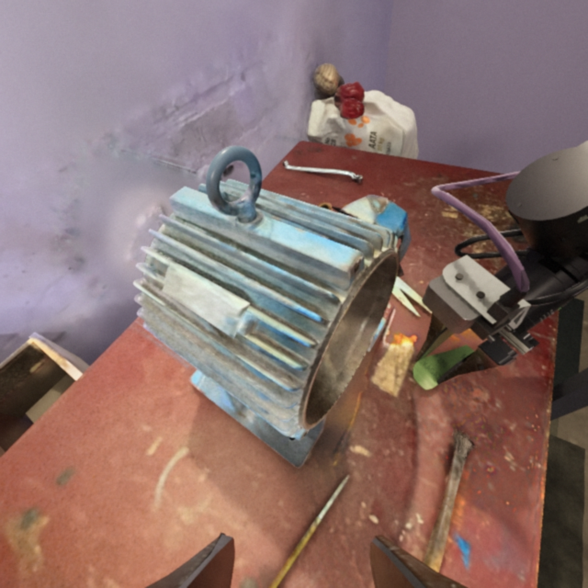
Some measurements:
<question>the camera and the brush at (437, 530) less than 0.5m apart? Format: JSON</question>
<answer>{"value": true}</answer>
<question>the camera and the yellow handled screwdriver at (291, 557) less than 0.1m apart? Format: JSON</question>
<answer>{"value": false}</answer>
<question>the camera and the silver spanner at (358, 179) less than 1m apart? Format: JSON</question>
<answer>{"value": true}</answer>
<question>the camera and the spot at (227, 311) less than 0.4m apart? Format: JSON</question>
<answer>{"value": true}</answer>
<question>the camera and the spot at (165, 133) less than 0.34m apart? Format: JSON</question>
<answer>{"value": false}</answer>
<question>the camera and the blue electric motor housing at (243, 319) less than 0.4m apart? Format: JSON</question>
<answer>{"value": true}</answer>
